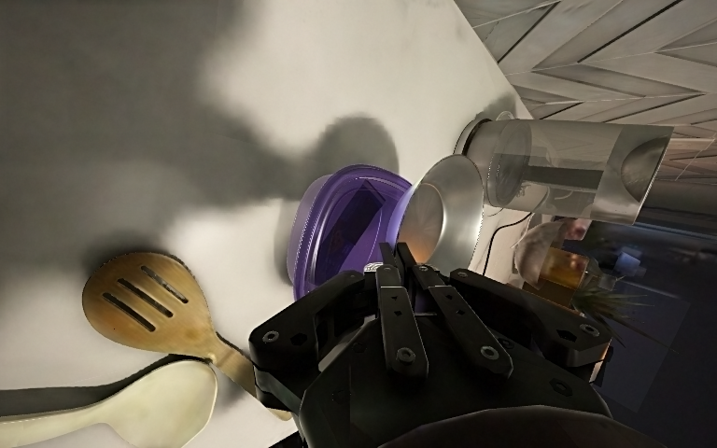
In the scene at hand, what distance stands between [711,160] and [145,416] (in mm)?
1215

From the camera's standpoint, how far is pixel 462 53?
36.7 cm

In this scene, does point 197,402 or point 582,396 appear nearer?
point 582,396

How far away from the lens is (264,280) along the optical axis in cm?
25.7

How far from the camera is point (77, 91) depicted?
0.471ft

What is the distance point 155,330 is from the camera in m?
0.193

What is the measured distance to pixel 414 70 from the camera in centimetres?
31.4

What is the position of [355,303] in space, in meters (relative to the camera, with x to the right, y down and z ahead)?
(-0.002, 0.039, 0.118)

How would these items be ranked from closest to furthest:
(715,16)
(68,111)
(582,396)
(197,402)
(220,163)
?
(582,396), (68,111), (220,163), (197,402), (715,16)

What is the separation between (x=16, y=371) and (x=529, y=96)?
79.5 centimetres

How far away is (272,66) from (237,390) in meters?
0.333

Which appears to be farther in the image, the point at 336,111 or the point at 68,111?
the point at 336,111

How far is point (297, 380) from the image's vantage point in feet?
0.249

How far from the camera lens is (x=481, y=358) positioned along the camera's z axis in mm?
69

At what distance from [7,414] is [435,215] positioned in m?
0.342

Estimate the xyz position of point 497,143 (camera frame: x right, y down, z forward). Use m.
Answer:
(0.215, -0.126, 0.377)

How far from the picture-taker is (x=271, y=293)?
0.873 ft
